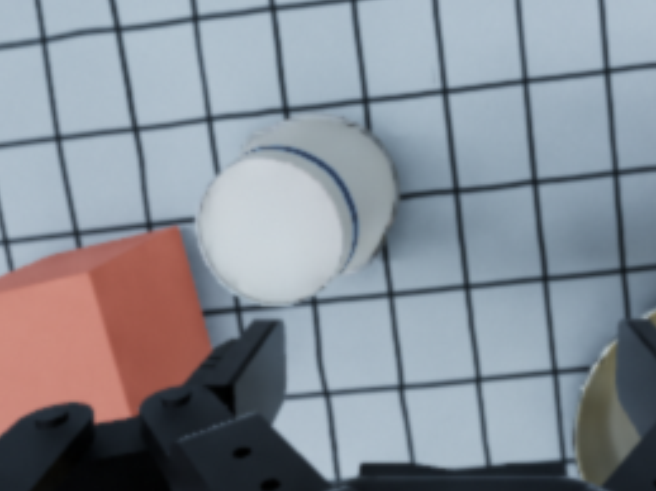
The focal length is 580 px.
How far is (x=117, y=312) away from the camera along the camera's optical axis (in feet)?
0.80

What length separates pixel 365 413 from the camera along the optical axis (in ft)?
0.99

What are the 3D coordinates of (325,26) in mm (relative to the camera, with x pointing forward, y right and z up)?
(258, 3, 102)

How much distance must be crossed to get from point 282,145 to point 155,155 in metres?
0.10

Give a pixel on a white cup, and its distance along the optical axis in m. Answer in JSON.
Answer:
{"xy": [307, 193], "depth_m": 0.200}

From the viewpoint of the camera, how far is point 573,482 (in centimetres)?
8.4

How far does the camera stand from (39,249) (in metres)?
0.32

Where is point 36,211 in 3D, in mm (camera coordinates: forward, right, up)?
(312, -131, 21)

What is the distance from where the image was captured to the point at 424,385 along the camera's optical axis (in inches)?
11.47

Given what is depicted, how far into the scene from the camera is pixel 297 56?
0.26m

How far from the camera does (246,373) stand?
129mm

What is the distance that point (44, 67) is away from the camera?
11.51 inches
